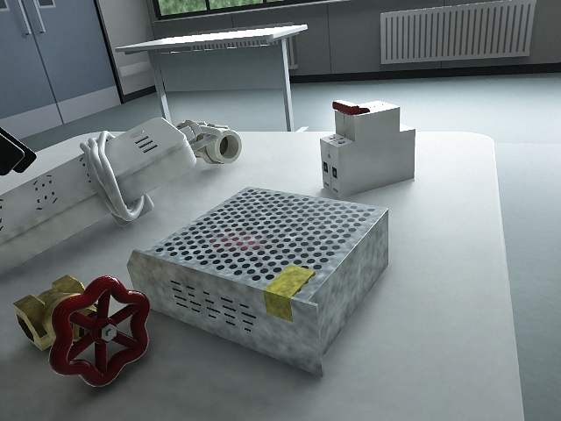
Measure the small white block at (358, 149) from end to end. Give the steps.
Actual size ≈ 8.3 cm
Edges: (320, 149), (415, 149)
Size in the image = 415 − 320 = 95 px
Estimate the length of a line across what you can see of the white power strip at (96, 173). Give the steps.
Actual size ≈ 8.2 cm
Edges: (81, 143), (122, 226)
Size in the image = √((122 − 81)² + (226 − 143)²) = 93 px
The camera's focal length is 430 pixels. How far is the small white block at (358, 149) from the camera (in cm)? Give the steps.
Depth = focal length × actual size / size in the image = 430 × 8.3 / 95 = 37.6 cm
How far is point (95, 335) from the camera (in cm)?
20.3
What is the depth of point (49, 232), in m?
0.312
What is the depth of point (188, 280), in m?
0.225
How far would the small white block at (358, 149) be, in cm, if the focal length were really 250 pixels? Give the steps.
Depth = focal length × actual size / size in the image = 250 × 8.3 / 95 = 21.8 cm
